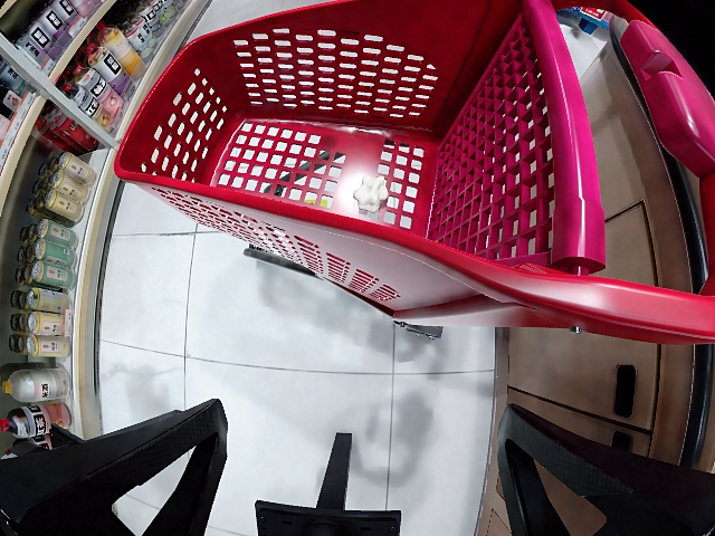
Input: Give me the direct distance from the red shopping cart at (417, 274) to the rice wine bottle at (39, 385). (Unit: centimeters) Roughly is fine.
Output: 108 cm.
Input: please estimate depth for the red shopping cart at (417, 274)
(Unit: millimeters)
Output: 201 mm.
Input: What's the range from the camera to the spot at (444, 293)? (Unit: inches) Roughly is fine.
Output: 8 in.
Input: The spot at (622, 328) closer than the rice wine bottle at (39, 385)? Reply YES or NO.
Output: YES.
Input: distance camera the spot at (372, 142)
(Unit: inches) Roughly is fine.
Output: 19 in.
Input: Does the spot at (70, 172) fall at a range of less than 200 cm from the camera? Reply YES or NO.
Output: YES.
